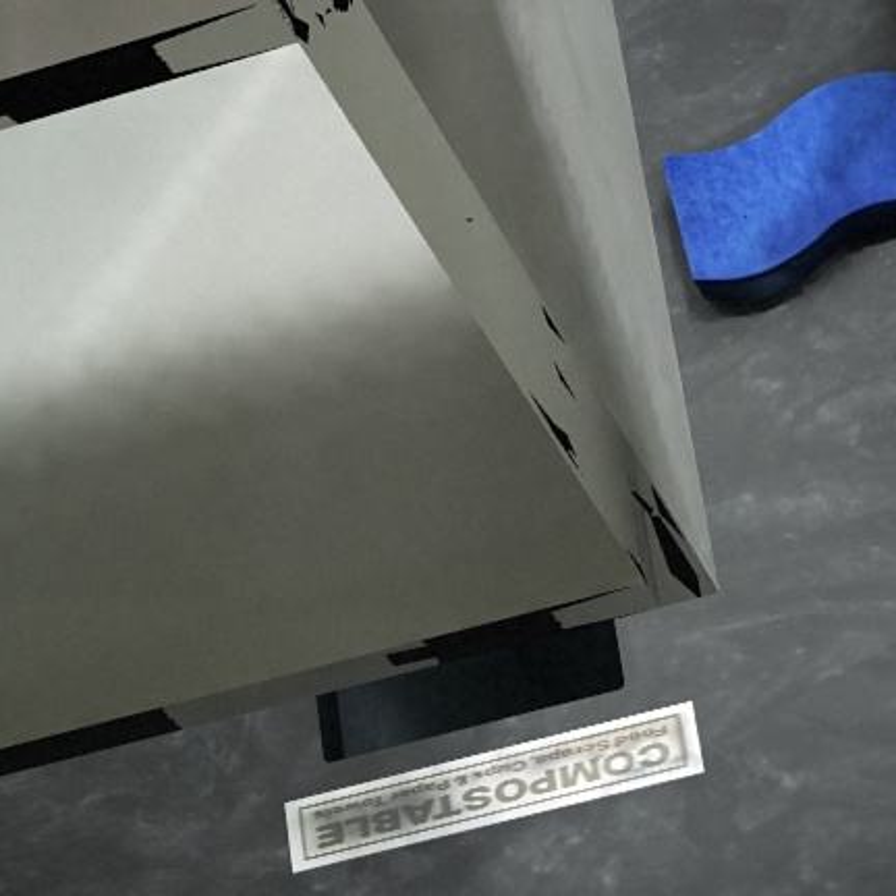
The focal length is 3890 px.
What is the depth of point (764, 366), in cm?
169.8
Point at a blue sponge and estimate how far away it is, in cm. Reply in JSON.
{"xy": [838, 185], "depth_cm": 170.2}
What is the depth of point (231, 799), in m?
1.687
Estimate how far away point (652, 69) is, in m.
1.785
